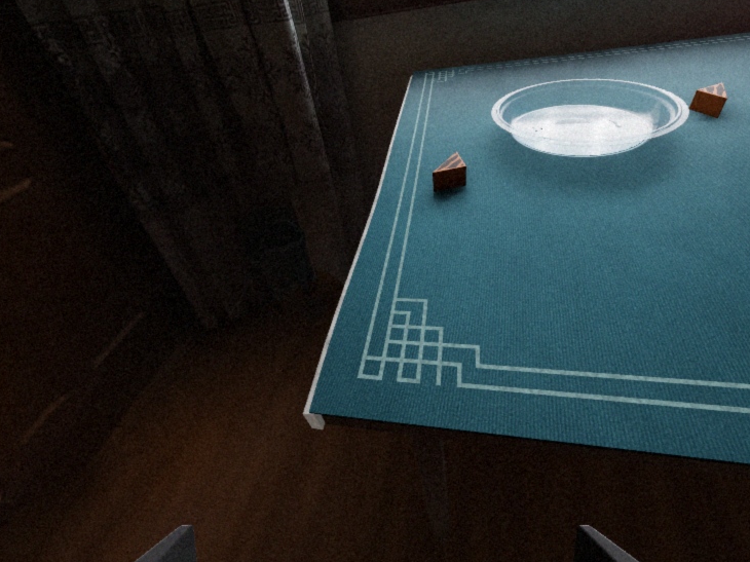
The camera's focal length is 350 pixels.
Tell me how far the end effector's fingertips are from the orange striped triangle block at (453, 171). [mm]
Around 384 mm
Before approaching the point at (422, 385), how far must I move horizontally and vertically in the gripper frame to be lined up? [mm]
31 mm to the right, then 45 mm down
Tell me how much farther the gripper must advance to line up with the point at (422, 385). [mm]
Around 154 mm
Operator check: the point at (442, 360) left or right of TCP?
Right
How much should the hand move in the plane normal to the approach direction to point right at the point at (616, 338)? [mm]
174 mm to the right, then 13 mm down
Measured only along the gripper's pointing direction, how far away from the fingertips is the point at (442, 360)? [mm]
Around 169 mm
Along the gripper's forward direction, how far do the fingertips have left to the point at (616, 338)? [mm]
Around 164 mm
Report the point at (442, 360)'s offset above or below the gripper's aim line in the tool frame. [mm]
33 mm down
